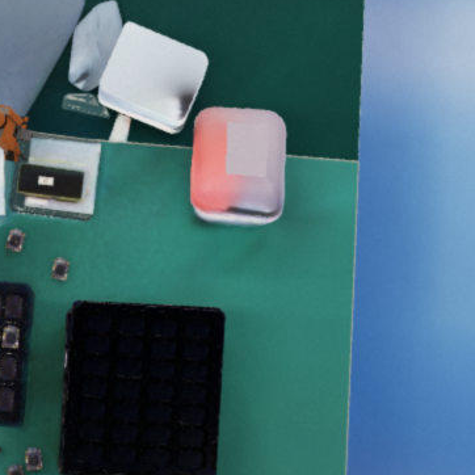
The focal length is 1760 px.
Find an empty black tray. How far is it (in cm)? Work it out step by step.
Location: (134, 392)
Endpoints: (67, 386), (220, 395)
Size in pixels = sqrt((220 - 67)^2 + (395 - 386)^2) = 153 px
Physical size: about 36.0 cm
Distance from the camera = focal length * physical size / size in pixels = 1760 * 36.0 / 153 = 414.1 cm
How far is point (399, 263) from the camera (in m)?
5.361
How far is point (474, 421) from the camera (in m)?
5.290
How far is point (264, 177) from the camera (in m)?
4.328
